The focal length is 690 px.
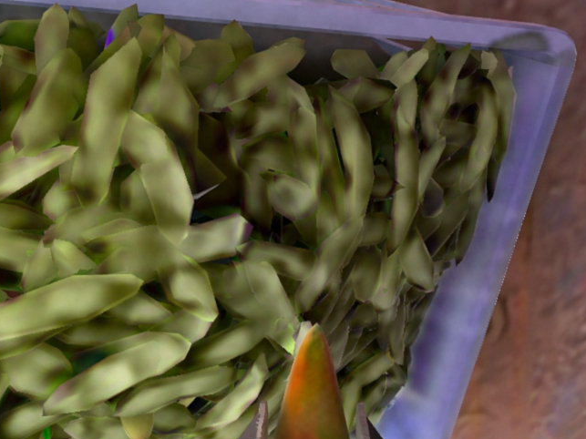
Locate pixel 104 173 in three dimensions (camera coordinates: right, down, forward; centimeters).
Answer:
(-5.4, -1.3, 20.0)

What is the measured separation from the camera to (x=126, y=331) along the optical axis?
0.224m

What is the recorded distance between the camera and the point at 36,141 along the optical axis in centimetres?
19.1

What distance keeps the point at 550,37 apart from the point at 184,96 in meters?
0.166

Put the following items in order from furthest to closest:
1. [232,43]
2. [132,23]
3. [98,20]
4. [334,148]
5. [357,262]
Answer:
1. [98,20]
2. [357,262]
3. [334,148]
4. [232,43]
5. [132,23]

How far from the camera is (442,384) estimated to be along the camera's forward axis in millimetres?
383

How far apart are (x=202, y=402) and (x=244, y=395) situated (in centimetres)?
1.6

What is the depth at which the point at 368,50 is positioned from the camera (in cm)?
36.7

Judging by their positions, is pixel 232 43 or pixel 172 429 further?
pixel 172 429

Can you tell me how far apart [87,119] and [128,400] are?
9.6 cm

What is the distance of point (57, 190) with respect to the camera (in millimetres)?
203

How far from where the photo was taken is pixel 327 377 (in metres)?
0.088

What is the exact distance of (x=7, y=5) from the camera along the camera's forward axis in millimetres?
336

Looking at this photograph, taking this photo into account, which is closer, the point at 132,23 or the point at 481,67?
the point at 132,23

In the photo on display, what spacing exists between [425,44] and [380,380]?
0.212 meters

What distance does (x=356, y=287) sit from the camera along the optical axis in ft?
0.945

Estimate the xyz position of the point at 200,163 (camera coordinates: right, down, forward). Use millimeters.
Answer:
(-28, -17, 206)

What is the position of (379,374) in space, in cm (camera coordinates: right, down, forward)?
(5.0, 8.9, 39.5)

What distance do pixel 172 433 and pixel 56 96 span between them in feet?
0.429

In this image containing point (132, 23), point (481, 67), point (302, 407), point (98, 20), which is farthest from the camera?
point (98, 20)

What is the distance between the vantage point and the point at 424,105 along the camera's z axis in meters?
0.277

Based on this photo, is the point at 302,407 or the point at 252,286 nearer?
the point at 302,407

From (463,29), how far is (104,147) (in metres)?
0.151
